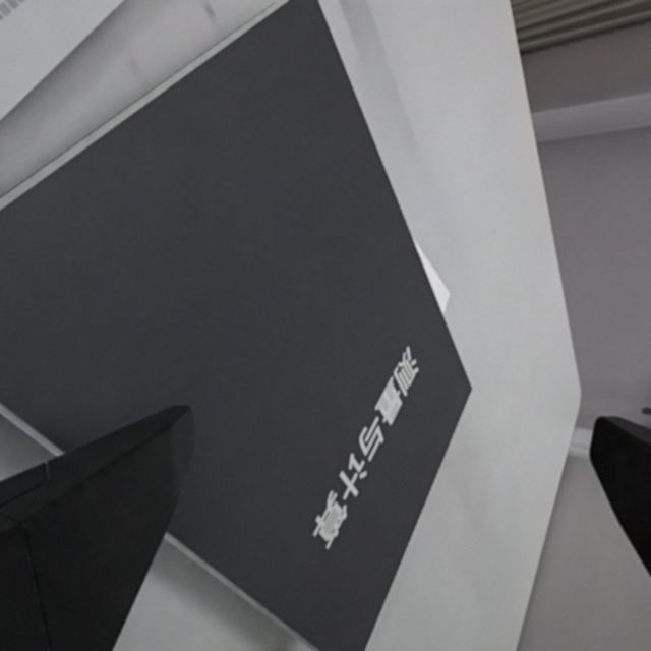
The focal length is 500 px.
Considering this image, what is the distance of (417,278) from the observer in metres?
0.275

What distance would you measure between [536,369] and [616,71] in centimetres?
153.5

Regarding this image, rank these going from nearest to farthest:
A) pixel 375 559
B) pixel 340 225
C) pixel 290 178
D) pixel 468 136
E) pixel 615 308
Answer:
1. pixel 290 178
2. pixel 340 225
3. pixel 375 559
4. pixel 468 136
5. pixel 615 308

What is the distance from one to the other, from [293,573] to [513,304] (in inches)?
15.87

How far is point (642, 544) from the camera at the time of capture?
0.296 ft

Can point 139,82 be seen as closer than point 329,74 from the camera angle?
Yes

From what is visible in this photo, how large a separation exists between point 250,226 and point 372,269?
3.13 inches

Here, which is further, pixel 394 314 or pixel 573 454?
pixel 573 454

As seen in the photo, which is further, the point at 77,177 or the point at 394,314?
the point at 394,314

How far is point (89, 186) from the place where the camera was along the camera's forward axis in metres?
0.134

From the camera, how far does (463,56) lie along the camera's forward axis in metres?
0.392

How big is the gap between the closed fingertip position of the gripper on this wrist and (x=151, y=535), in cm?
5.2

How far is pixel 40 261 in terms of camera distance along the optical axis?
0.125m

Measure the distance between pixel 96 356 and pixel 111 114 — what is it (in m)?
0.093

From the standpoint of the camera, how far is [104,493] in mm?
75

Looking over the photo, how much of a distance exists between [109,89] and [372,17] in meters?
0.186

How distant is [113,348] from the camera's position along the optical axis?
14.2cm

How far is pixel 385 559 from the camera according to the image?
0.264m

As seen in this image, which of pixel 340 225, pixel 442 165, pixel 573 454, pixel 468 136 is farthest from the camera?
pixel 573 454

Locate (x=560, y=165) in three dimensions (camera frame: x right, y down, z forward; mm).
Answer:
(726, -494, 1546)

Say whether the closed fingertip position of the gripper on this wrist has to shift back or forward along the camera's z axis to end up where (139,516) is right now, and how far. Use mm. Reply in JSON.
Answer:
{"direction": "back", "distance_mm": 24}

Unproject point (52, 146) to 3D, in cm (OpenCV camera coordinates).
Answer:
(-8.8, -5.8, 16.3)

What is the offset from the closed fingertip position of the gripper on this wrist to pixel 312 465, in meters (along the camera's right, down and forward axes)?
(-0.020, 0.036, 0.103)

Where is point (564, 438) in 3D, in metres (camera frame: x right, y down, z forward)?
(0.358, 0.170, 0.753)

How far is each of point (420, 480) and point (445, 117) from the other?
0.262 meters

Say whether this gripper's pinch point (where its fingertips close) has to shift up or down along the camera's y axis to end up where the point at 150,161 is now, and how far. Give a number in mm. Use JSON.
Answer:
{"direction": "up", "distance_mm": 72}

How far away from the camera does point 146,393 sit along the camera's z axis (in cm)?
15.0
